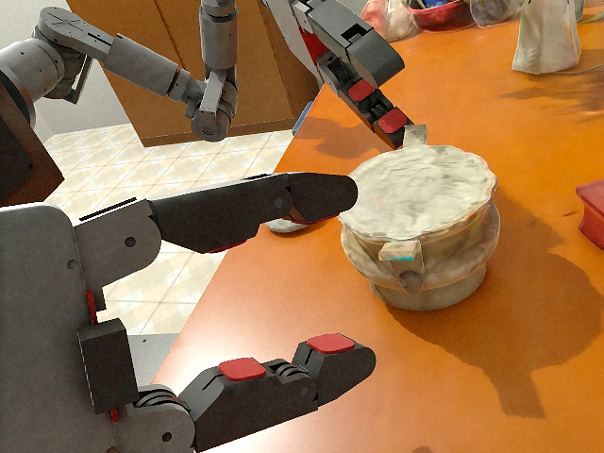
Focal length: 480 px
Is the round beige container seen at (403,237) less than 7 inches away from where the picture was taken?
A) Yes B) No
B
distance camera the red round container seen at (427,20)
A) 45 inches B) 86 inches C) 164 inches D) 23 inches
A
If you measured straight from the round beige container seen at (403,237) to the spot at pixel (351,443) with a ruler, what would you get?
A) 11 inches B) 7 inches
B
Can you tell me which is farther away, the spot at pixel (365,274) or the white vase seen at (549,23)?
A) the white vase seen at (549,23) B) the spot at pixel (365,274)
A
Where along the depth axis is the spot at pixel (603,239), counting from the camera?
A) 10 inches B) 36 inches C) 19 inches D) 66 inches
C
